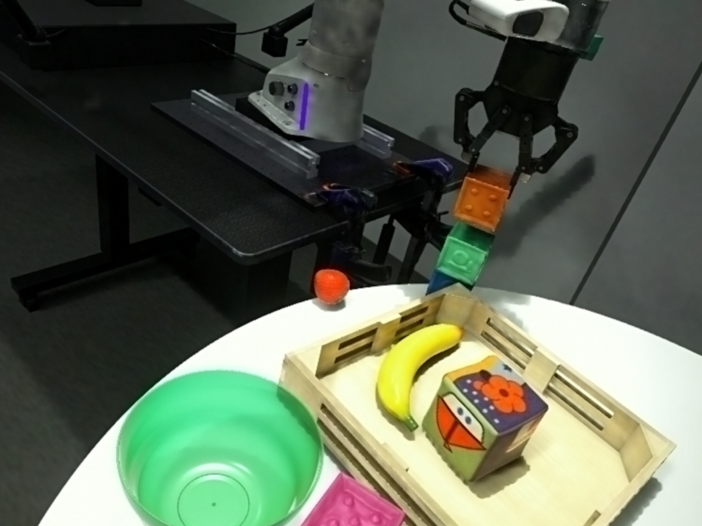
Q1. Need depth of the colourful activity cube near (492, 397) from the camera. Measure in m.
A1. 0.550

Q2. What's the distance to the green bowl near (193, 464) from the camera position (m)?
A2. 0.507

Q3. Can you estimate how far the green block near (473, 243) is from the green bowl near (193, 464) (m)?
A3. 0.428

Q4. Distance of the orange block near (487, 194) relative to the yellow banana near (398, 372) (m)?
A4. 0.233

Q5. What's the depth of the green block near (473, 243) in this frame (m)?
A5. 0.746

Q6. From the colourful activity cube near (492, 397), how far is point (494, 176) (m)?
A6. 0.279

